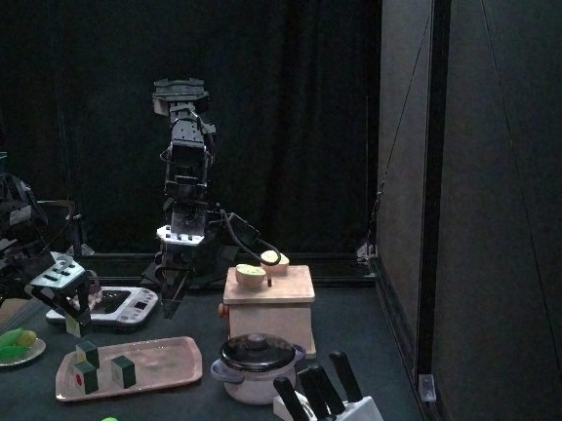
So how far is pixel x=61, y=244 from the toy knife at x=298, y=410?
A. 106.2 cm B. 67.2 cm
A.
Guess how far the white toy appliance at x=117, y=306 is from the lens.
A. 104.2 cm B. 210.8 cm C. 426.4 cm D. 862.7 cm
A.
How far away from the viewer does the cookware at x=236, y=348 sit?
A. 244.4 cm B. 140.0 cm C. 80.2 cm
C.
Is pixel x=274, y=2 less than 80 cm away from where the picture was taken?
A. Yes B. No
B.
